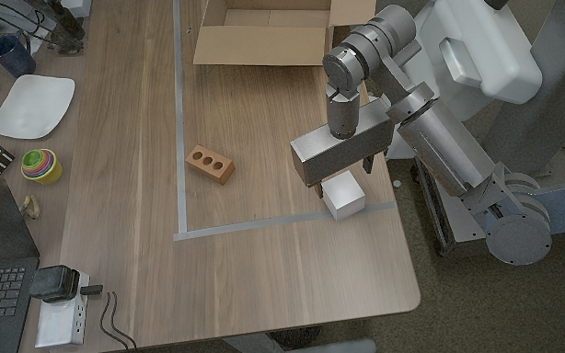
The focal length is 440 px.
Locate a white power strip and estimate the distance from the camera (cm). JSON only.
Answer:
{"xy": [55, 324], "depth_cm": 83.7}

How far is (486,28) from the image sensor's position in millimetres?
1086

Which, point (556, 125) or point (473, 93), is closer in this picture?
point (556, 125)

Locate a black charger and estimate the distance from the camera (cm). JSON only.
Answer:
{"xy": [44, 281], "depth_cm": 82.5}

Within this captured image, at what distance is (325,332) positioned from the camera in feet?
5.384

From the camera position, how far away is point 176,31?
124.5 cm

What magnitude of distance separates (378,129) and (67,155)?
33.44 inches

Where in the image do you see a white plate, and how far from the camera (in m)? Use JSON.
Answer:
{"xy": [24, 107], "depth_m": 1.242}

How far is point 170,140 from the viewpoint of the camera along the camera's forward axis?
106.8cm

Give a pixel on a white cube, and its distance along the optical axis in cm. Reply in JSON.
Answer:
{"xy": [347, 188], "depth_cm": 87.6}

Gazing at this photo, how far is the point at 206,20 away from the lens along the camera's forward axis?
3.566 feet

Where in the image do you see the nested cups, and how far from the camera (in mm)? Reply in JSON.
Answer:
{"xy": [40, 172], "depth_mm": 1062}

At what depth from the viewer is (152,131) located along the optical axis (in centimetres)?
108.7

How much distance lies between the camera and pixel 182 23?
125.9 cm

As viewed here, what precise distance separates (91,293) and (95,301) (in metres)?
0.029

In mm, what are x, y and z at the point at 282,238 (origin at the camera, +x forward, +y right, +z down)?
(913, 1, 129)

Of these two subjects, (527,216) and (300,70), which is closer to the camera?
(527,216)

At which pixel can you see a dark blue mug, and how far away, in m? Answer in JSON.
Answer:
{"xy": [4, 51], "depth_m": 1.276}

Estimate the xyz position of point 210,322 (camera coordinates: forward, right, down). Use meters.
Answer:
(0.849, -0.140, 0.282)

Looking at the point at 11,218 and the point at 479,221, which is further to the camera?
the point at 11,218

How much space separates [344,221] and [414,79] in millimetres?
616

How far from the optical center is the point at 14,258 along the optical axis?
101.3 centimetres

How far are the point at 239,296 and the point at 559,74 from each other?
858 mm
